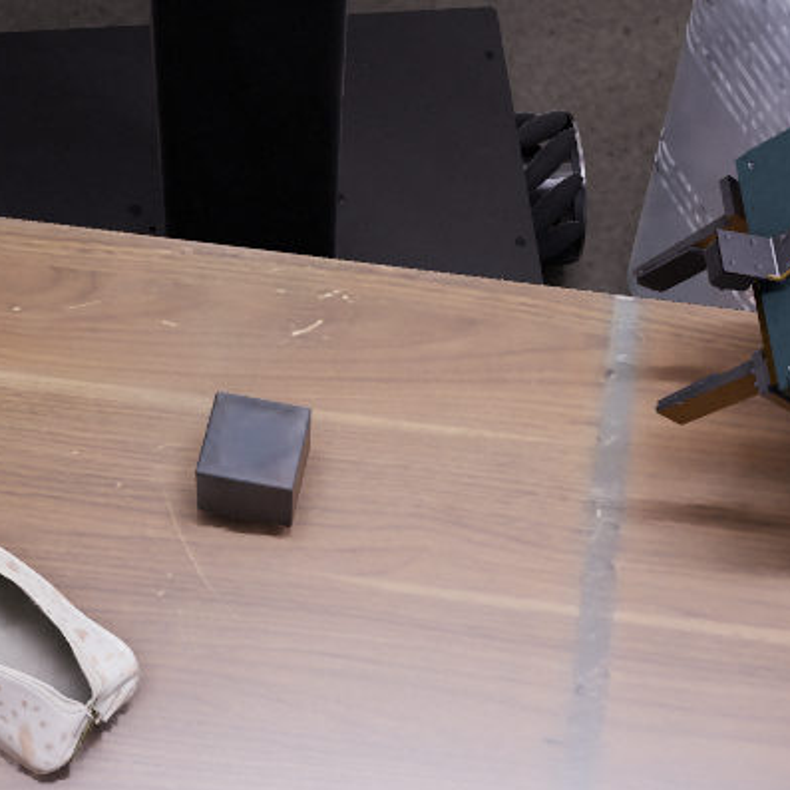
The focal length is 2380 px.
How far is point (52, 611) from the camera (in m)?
1.30
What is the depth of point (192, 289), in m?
1.46
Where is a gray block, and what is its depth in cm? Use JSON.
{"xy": [261, 442], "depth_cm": 135.3}
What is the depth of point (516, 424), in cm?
142.7
